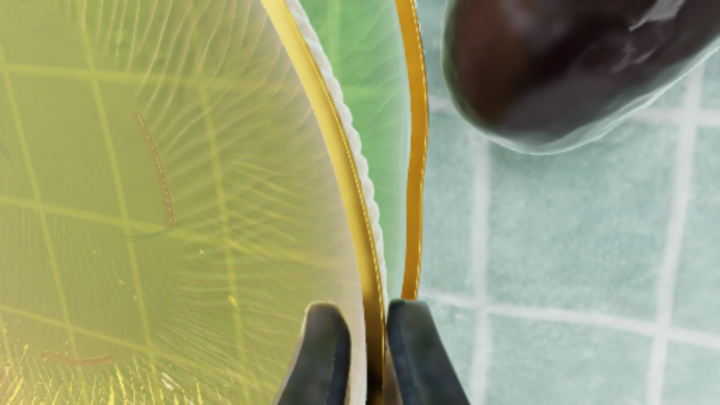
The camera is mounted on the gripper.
Along the camera's viewing axis, point <488, 300> is 16.3cm out.
Along the camera's viewing axis, point <696, 101> is 13.2cm out.
The depth gap between point <312, 87> and the farther point <699, 165> is 4.9cm.
The depth of point <558, 163> is 14.5cm.
